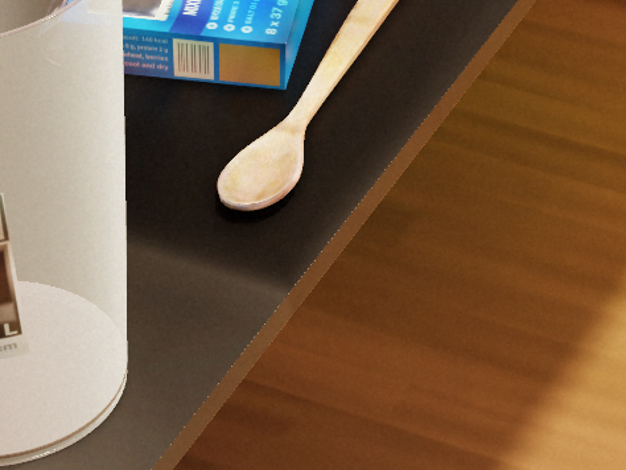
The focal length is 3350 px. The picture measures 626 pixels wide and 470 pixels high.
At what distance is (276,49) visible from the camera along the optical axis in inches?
85.08

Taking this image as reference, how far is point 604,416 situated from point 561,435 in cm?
4.6

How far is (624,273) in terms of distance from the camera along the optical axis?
10.494ft

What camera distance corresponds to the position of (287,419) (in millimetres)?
3055

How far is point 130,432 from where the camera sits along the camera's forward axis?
6.342 ft

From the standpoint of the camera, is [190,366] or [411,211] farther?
[411,211]

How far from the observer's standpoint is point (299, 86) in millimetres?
2186

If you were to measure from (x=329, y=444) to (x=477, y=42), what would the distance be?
0.875 metres

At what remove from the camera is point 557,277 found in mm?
3197

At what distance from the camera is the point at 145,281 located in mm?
2037

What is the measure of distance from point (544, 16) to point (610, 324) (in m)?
0.499

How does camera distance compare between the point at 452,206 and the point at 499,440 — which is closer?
the point at 499,440

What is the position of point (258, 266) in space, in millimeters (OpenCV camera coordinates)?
(-33, 19, 2045)

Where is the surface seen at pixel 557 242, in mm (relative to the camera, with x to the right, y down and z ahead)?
(237, 7, 3239)

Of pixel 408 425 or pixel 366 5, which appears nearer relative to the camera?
pixel 366 5

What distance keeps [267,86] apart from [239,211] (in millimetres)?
127

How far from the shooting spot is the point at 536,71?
3.453 m
